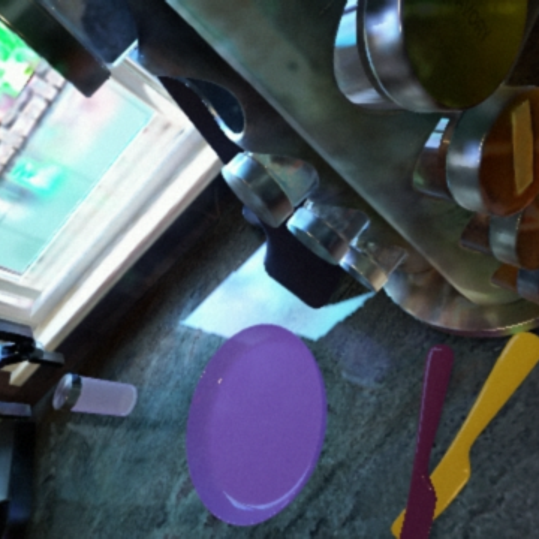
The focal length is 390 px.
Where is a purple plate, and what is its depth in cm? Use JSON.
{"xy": [232, 430], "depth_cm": 41.6}
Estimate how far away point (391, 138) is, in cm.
13.8
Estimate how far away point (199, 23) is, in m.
0.108
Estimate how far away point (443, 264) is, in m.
0.227
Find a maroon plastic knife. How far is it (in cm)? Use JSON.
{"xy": [439, 358], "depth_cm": 30.4}
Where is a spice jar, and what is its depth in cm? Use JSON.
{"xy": [518, 129], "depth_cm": 13.0}
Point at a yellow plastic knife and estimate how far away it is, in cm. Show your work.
Location: (518, 354)
Edges: (436, 496), (534, 333)
Apparent span = √((534 − 436)² + (496 − 333)²) = 190 px
Physical span ≈ 13.3 cm
Distance = focal length × physical span / apparent span = 390 × 13.3 / 190 = 27.3 cm
